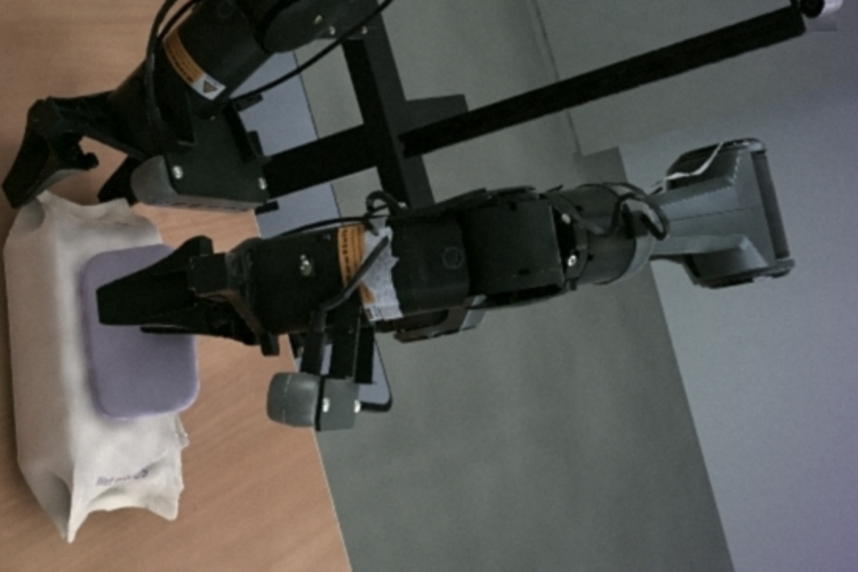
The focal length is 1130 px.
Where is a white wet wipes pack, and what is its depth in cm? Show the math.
Pixel: (139, 384)
Edges: (12, 369), (196, 357)
Size in the image = sqrt((196 - 12)^2 + (369 - 357)^2) = 184 px
Physical size: about 12.7 cm
Distance = focal length * physical size / size in the image = 1130 * 12.7 / 184 = 78.0 cm
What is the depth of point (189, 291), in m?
0.629
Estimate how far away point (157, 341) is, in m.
0.727
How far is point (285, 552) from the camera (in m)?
0.946
